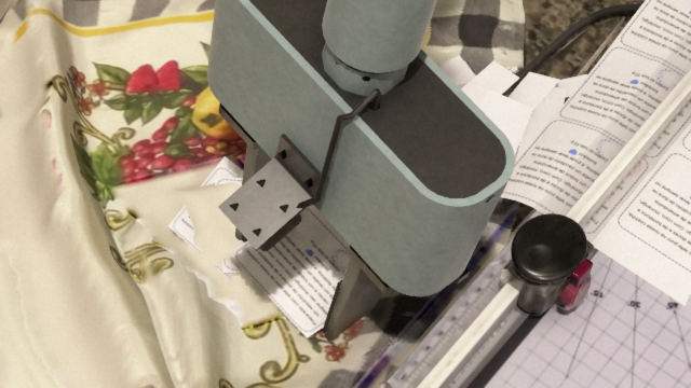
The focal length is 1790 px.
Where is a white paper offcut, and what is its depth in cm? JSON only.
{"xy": [538, 84], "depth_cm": 98.3}
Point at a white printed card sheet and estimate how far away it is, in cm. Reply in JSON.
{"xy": [572, 136], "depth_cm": 89.6}
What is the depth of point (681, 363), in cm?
82.3
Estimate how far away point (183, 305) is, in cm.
87.4
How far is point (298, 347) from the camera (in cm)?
88.7
